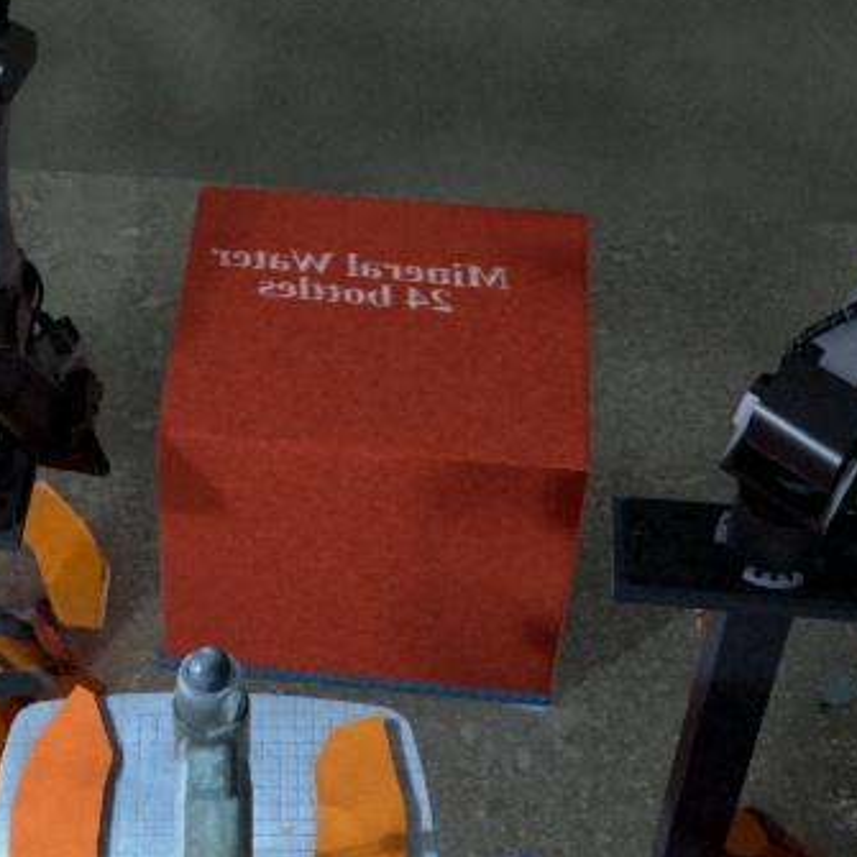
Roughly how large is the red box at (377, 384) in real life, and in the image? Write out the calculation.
Physical size ~ 42.9 cm
Endpoints: (355, 687), (392, 199)
Apparent size = sqrt((392 - 355)**2 + (687 - 199)**2) = 489 px
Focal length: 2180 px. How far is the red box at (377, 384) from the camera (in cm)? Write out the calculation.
Distance from the camera = focal length * physical size / apparent size = 2180 * 42.9 / 489 = 191.3 cm
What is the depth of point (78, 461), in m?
1.92
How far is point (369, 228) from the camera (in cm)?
188.9
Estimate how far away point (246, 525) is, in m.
1.79
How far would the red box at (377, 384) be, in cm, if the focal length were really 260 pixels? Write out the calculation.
Distance from the camera = focal length * physical size / apparent size = 260 * 42.9 / 489 = 22.8 cm
